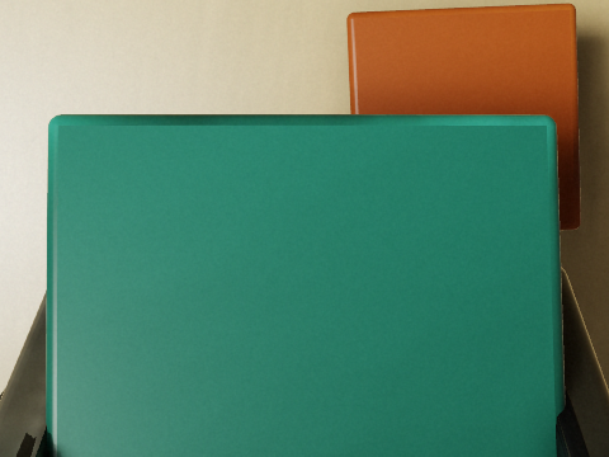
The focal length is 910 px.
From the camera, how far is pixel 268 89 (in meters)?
0.197

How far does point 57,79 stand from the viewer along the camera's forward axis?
0.199 m

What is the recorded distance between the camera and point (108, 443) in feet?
0.287

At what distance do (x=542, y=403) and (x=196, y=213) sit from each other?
0.126 feet

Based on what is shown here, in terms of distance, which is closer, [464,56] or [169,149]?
[169,149]

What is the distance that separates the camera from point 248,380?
0.289 feet

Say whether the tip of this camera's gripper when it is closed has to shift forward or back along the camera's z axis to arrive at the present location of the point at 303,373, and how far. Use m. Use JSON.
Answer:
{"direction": "back", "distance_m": 0.031}

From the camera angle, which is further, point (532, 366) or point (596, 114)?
point (596, 114)

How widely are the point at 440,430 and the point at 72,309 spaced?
0.037m

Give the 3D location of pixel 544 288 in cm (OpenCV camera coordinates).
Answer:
(2.4, 0.6, 8.9)

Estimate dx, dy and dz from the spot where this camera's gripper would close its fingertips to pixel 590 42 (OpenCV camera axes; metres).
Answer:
(0.060, -0.050, 0.074)

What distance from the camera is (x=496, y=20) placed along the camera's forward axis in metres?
0.155

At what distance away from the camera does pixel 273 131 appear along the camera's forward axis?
0.295ft

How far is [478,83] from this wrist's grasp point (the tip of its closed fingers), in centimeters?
5.9

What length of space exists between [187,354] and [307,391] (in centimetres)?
1.2

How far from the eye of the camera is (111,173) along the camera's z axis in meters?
0.089

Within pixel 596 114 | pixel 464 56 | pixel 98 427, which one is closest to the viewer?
pixel 98 427

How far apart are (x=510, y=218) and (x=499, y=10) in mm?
76

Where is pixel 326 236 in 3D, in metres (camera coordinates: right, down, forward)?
(0.002, 0.001, 0.089)

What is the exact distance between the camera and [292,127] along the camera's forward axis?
0.295 feet

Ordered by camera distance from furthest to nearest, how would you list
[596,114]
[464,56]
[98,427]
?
[596,114]
[464,56]
[98,427]

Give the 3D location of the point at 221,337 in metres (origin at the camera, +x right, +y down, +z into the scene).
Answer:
(-0.008, 0.010, 0.088)

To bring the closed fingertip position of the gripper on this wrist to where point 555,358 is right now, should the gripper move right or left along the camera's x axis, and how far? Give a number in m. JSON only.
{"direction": "right", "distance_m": 0.024}

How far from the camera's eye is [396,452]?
0.088 m

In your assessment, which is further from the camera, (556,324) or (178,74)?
(178,74)

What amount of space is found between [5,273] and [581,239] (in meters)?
0.127

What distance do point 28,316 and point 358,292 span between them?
0.134 m
